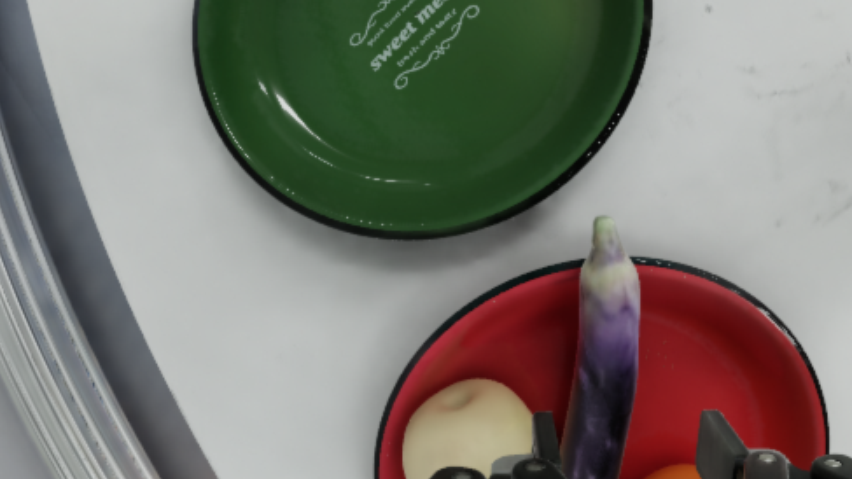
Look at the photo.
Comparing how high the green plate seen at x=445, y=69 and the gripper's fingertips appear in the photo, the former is higher.
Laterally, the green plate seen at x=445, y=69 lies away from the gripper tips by 7.3 centimetres left.
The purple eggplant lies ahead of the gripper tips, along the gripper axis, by 6.9 centimetres.
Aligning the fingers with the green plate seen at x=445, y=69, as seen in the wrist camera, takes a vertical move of 13.6 centimetres up.
